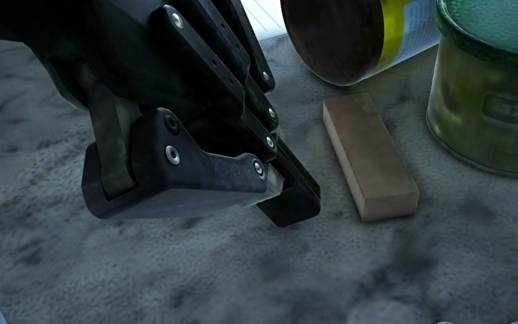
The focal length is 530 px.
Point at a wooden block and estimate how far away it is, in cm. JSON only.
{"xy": [385, 182], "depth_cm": 23.5}
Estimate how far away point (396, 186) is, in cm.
23.3
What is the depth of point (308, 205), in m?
0.21
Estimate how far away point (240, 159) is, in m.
0.17
